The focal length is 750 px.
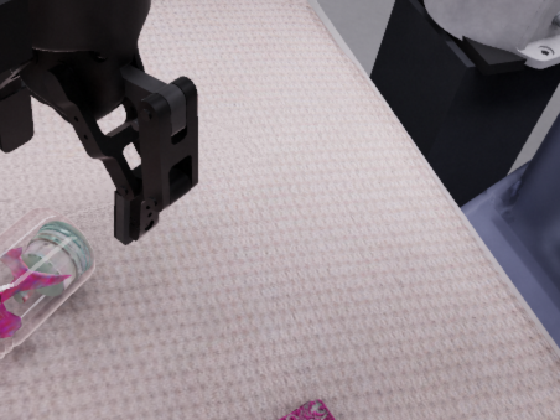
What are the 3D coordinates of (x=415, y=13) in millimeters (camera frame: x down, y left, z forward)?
(-210, -144, 804)

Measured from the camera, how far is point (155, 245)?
52.3cm

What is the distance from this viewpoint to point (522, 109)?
837 millimetres

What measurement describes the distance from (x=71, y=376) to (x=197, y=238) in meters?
0.14

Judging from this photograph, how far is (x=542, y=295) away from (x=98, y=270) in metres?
0.48

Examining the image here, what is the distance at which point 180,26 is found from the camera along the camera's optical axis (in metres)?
0.70

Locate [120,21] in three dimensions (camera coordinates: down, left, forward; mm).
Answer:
(-75, 63, 293)

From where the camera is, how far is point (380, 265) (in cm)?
54.8

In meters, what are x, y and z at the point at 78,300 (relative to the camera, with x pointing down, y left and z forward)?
(0.059, 0.132, 0.482)

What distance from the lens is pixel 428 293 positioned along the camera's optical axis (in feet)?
1.77

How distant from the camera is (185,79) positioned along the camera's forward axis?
309 mm

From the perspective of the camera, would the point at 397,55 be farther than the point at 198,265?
Yes

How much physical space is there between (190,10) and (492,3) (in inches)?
11.50

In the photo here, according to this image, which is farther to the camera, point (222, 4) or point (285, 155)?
point (222, 4)

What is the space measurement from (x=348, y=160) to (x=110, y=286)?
0.755 ft

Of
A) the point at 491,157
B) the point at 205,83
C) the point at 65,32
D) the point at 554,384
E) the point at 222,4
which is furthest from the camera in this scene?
the point at 491,157

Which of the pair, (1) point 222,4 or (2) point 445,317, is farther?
(1) point 222,4

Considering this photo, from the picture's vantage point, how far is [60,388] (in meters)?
0.44

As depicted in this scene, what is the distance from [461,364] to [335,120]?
244mm

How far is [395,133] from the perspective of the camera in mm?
653

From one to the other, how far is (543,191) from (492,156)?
5.06 inches

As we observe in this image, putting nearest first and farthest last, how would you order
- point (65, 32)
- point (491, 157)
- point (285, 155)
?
point (65, 32)
point (285, 155)
point (491, 157)

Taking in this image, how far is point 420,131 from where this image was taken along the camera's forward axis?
0.83m
